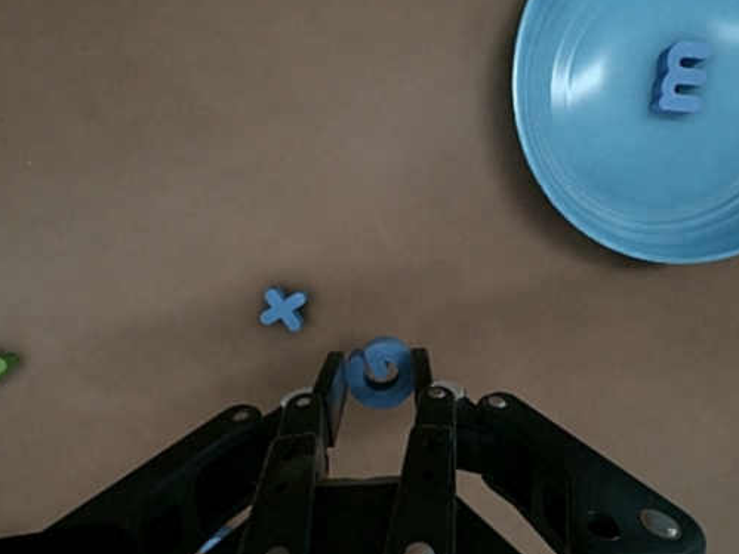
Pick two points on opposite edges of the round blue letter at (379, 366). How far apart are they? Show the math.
Physical size ~ 3.3 cm
Edge pixels: (379, 336), (379, 408)
Apparent size = 408 - 336 = 72 px
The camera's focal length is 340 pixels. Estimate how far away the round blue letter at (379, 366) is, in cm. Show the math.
Depth = focal length * physical size / apparent size = 340 * 3.3 / 72 = 15.6 cm
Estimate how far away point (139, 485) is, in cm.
8.2
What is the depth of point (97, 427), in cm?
22.6
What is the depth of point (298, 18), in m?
0.19
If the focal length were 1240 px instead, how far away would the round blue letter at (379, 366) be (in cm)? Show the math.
Depth = focal length * physical size / apparent size = 1240 * 3.3 / 72 = 56.8 cm
